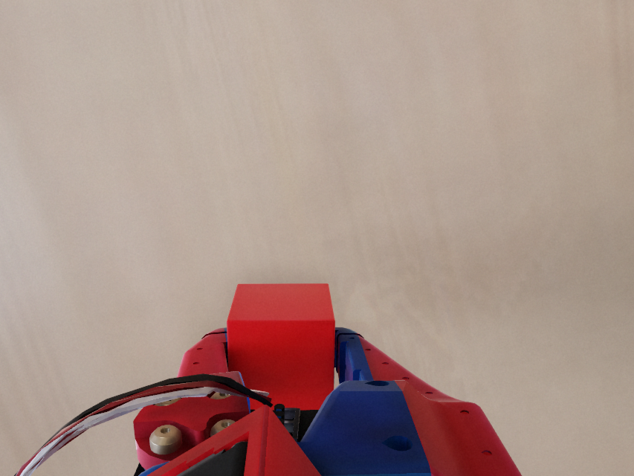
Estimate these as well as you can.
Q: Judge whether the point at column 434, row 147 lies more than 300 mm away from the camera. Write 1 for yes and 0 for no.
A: 0
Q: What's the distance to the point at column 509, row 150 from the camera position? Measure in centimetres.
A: 20.7
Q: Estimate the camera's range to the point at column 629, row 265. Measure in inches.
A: 8.6
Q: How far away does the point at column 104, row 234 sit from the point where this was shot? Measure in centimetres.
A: 21.0
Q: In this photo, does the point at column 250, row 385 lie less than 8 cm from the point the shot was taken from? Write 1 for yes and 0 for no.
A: 0
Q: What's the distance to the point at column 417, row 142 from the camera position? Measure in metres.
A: 0.205
